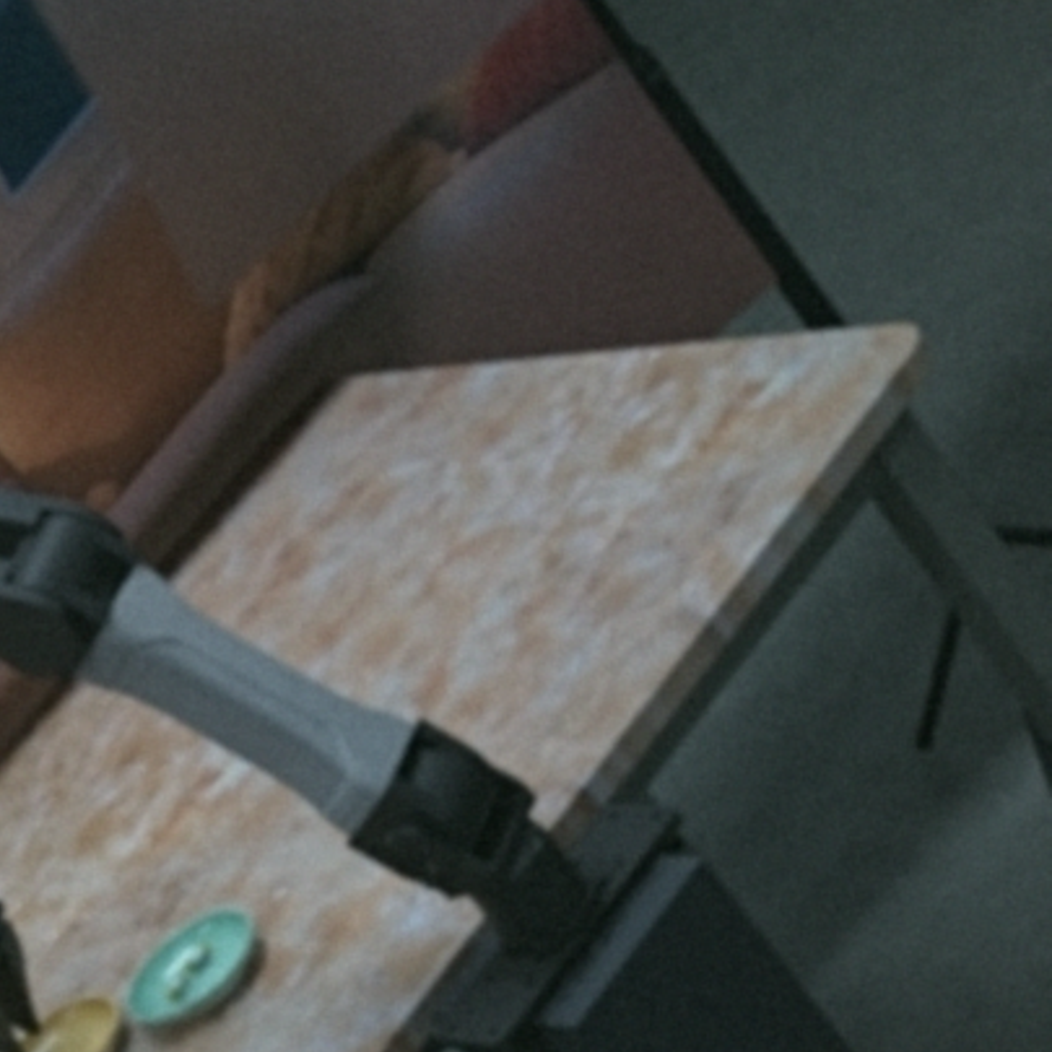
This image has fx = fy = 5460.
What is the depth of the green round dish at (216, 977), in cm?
357.9
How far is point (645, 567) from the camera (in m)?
3.62
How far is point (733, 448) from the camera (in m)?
3.67
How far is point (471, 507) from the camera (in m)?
3.86
